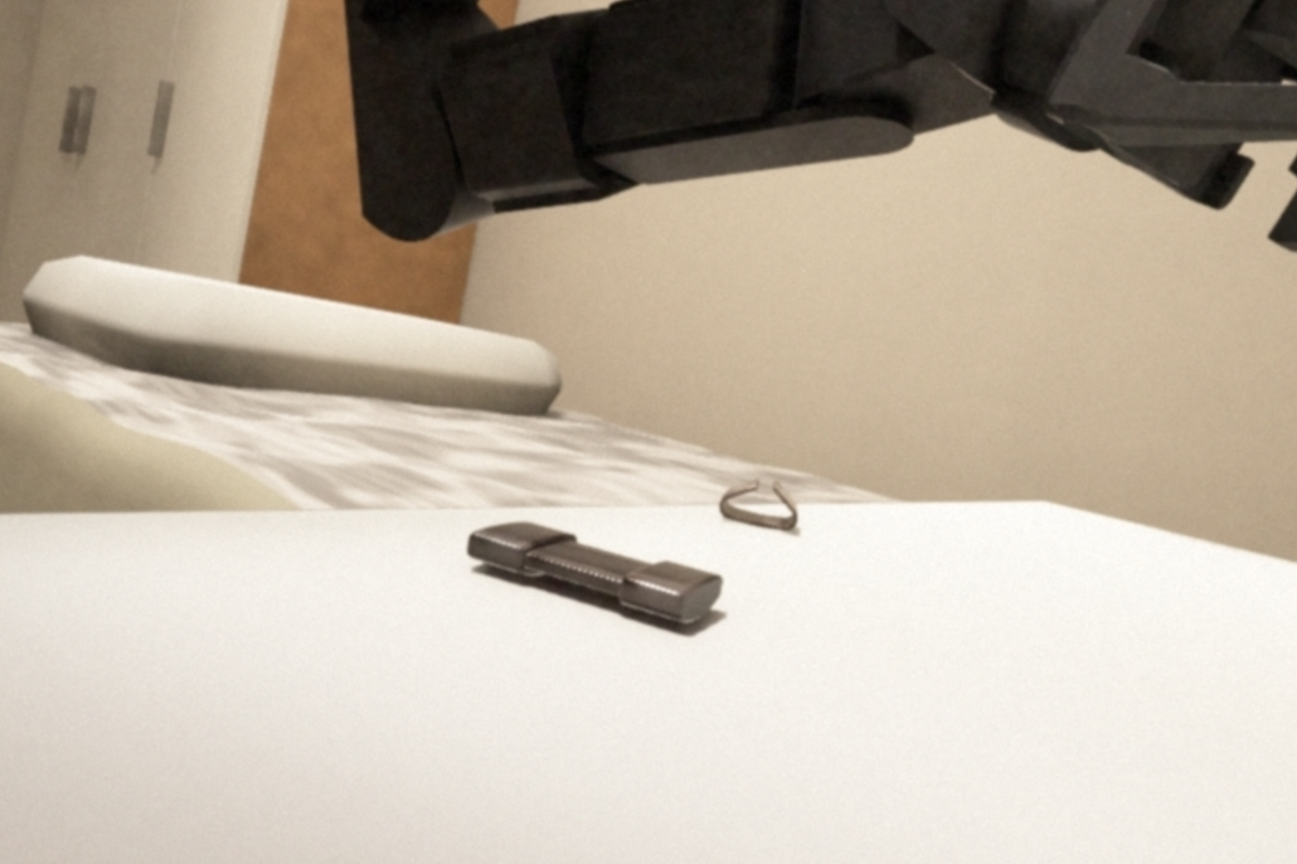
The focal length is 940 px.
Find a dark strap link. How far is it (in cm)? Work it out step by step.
Pixel: (579, 566)
Endpoints: (469, 534), (716, 602)
Size in the image = sqrt((716 - 469)**2 + (602 - 534)**2) = 256 px
True size ~ 2.1 cm
Depth = focal length * true size / size in the image = 940 * 2.1 / 256 = 7.7 cm
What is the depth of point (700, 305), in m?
1.674
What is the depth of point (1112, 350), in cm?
125.0
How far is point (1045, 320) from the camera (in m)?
1.306
